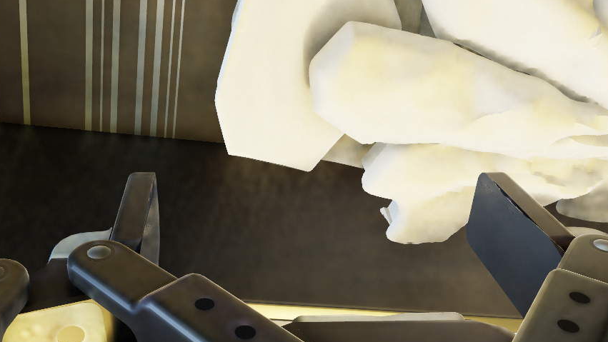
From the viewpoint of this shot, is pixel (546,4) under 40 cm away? yes
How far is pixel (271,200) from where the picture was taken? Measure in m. I'd estimate 0.297 m.
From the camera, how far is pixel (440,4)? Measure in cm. Roughly 22.9 cm.
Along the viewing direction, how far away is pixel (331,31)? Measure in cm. Approximately 22.9 cm.
